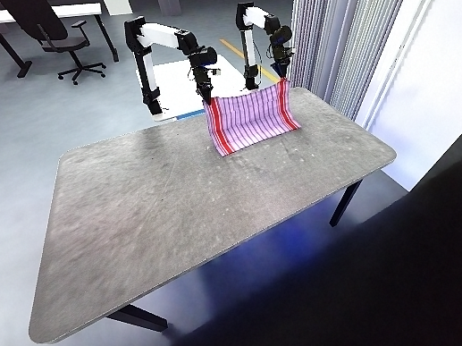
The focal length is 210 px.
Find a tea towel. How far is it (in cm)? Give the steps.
Position in the image: (273, 113)
Opposite edges: (246, 94), (259, 141)
Span in the image = sqrt((259 - 246)^2 + (141 - 94)^2) = 49 px
Actual span ≈ 24.4 cm
Depth = focal length * actual span / span in the image = 210 * 24.4 / 49 = 104.6 cm
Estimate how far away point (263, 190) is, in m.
0.801
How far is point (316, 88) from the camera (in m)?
2.274
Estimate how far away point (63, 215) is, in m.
0.724
